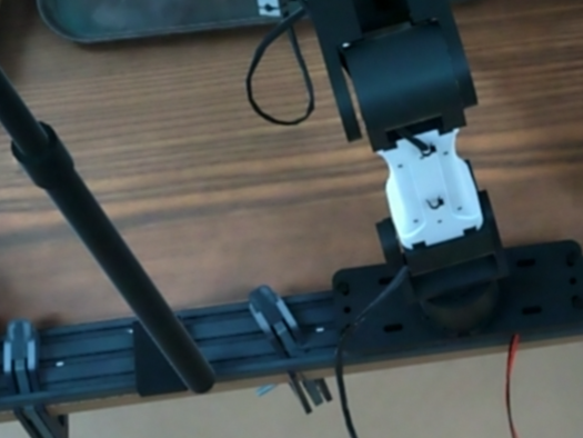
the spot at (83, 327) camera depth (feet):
7.0
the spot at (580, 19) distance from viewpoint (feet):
7.2
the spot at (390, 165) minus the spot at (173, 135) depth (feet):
-1.3
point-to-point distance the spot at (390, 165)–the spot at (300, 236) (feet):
1.2
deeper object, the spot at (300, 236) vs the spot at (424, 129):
spot at (300, 236)
